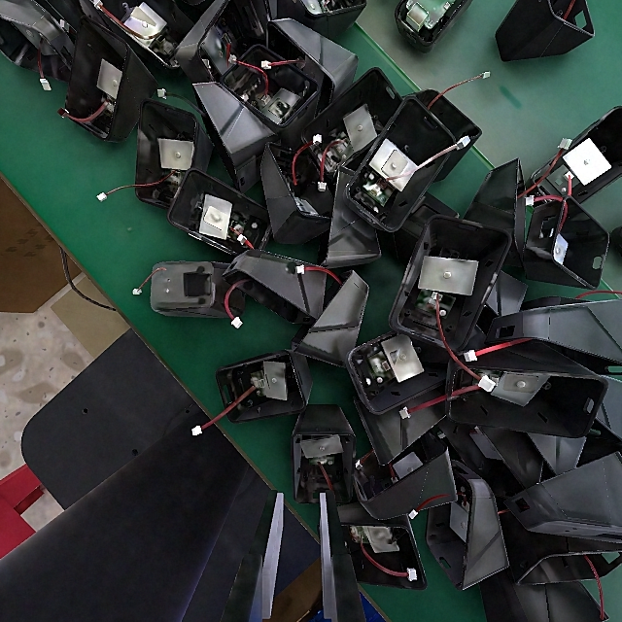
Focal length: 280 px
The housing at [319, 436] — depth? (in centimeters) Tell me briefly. From where the picture was taken, the housing at [319, 436] is about 19.3 cm away.
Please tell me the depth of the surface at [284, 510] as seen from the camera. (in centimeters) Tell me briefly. The surface at [284, 510] is at a depth of 53.9 cm.
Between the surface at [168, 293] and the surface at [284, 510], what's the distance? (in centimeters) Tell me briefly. The distance from the surface at [168, 293] to the surface at [284, 510] is 52.9 cm.
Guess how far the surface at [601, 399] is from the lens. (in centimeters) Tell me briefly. In this image, the depth of the surface at [601, 399] is roughly 13.1 cm.
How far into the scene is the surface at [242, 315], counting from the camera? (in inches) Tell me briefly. The surface at [242, 315] lies at roughly 8.5 in from the camera.
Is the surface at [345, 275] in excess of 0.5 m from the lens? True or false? False
